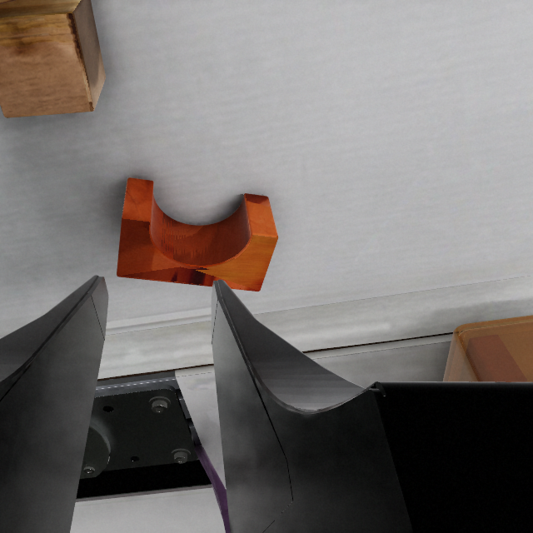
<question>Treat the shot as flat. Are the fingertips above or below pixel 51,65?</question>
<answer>below</answer>
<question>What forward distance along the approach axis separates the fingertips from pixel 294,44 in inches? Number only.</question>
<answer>3.2</answer>
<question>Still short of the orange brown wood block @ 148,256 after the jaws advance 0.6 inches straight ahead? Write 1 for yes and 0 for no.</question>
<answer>1</answer>
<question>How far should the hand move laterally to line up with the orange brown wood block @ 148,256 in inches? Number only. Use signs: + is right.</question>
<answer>-0.3</answer>
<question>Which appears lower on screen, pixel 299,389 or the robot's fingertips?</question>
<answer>pixel 299,389</answer>
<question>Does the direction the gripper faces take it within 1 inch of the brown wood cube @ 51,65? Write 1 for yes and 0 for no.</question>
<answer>0</answer>
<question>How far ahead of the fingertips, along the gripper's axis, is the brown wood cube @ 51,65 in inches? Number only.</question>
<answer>2.1</answer>
